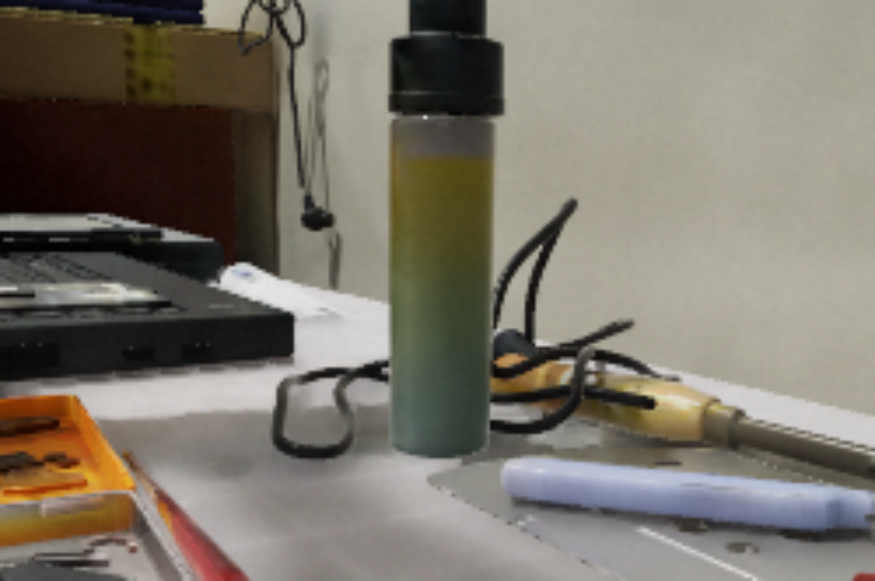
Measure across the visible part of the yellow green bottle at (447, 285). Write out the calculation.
Actual span ≈ 3.2 cm
Edge pixels: (389, 285), (493, 285)
Span in pixels = 493 - 389 = 104 px
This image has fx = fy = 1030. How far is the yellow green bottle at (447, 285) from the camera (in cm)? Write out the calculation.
Depth = focal length · actual span / span in pixels = 1030 · 3.2 / 104 = 31.7 cm
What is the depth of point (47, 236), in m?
0.722
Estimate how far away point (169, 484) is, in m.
0.292
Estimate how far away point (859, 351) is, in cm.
52.8
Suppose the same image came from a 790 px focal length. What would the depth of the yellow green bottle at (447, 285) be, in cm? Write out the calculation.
Depth = focal length · actual span / span in pixels = 790 · 3.2 / 104 = 24.3 cm
